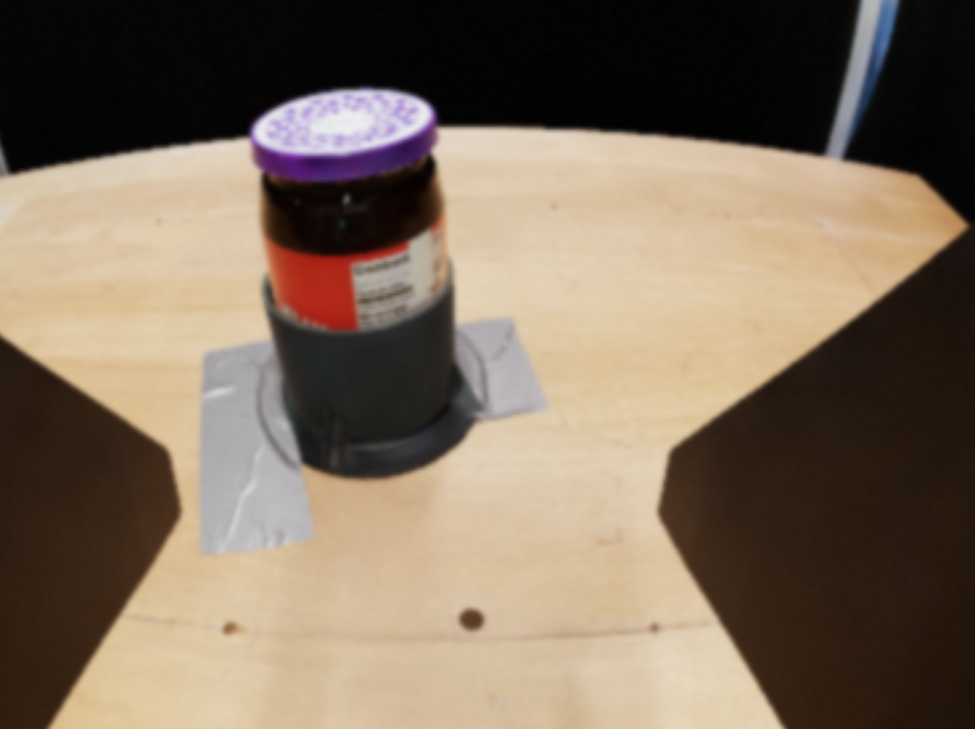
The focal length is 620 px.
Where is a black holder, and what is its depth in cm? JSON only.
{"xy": [384, 371], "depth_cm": 23.7}
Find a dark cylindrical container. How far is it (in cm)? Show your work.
Location: (358, 276)
Opposite edges: (264, 256), (446, 235)
Apparent span = sqrt((446 - 264)**2 + (256 - 235)**2) = 183 px
True span ~ 6.7 cm
Depth = focal length * true span / apparent span = 620 * 6.7 / 183 = 22.7 cm
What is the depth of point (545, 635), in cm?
21.0
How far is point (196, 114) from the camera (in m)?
0.755
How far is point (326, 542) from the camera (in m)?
0.239
